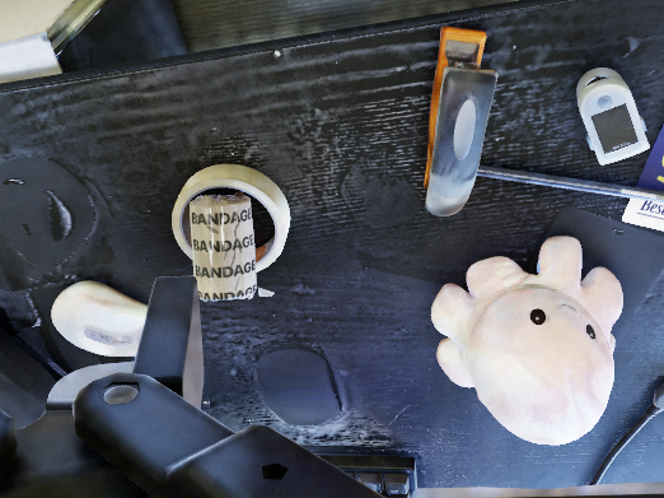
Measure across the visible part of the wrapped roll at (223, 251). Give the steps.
True size ~ 8.1 cm
Endpoints: (220, 195), (226, 299)
Apparent size = sqrt((226 - 220)**2 + (299 - 195)**2) = 104 px
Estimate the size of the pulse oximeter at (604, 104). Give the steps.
True size ~ 6.6 cm
Endpoints: (591, 70), (626, 157)
Apparent size = sqrt((626 - 591)**2 + (157 - 70)**2) = 94 px
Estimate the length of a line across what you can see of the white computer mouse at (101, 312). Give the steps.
True size ~ 6.3 cm
Endpoints: (86, 350), (111, 288)
Apparent size = sqrt((111 - 86)**2 + (350 - 288)**2) = 67 px
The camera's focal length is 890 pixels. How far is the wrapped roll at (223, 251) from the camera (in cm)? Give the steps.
Distance from the camera = focal length * true size / apparent size = 890 * 8.1 / 104 = 69.3 cm
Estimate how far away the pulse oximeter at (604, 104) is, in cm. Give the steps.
Distance from the camera = focal length * true size / apparent size = 890 * 6.6 / 94 = 62.5 cm
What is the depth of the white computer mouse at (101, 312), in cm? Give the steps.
Distance from the camera = focal length * true size / apparent size = 890 * 6.3 / 67 = 83.7 cm
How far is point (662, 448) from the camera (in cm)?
80.3
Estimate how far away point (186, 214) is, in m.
0.737
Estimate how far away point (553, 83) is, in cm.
64.2
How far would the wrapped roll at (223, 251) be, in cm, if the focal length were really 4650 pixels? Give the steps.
Distance from the camera = focal length * true size / apparent size = 4650 * 8.1 / 104 = 362.2 cm
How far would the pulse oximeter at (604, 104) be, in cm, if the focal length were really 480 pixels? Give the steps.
Distance from the camera = focal length * true size / apparent size = 480 * 6.6 / 94 = 33.7 cm
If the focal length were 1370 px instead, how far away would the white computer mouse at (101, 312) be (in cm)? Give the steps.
Distance from the camera = focal length * true size / apparent size = 1370 * 6.3 / 67 = 128.8 cm
